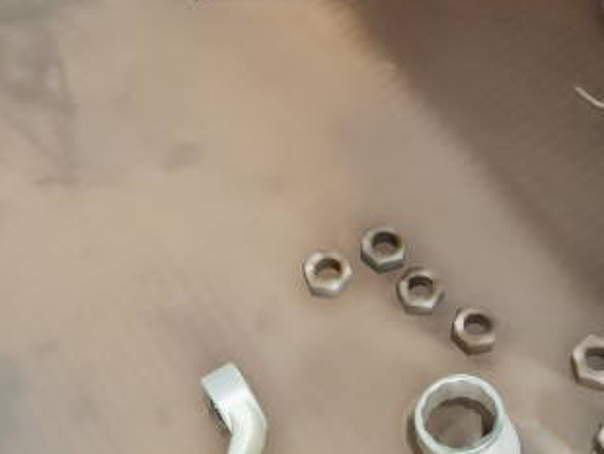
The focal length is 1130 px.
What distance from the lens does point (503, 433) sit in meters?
0.315

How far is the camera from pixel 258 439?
12.79 inches

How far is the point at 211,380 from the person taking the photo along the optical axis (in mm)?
330

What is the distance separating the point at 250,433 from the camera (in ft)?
1.056

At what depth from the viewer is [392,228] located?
0.366 metres

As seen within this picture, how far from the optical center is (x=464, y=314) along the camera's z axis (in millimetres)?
348
